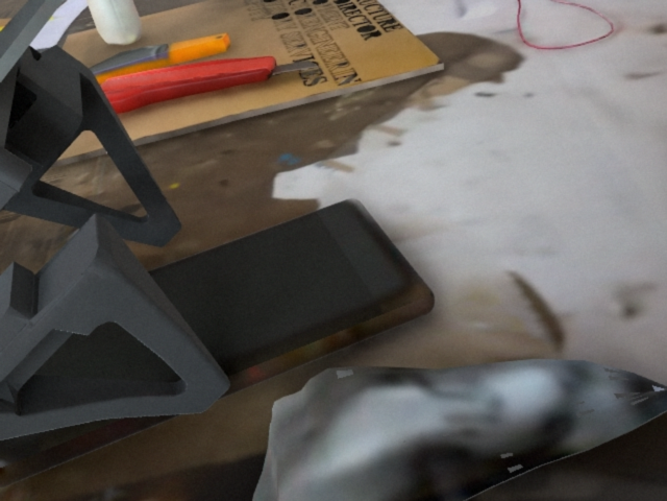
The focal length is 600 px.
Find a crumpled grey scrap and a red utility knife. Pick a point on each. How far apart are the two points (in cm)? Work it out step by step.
Crumpled grey scrap: at (545, 414), depth ≈ 17.4 cm
Red utility knife: at (241, 69), depth ≈ 41.8 cm
Offset in the image plane ≈ 21.4 cm
Depth offset = 41.8 - 17.4 = 24.4 cm
Total distance = sqrt(offset in the image plane^2 + depth offset^2) = sqrt(21.4^2 + 24.4^2) = 32.5 cm
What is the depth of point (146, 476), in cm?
19.9
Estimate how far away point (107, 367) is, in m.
0.222
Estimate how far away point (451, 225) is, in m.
0.275
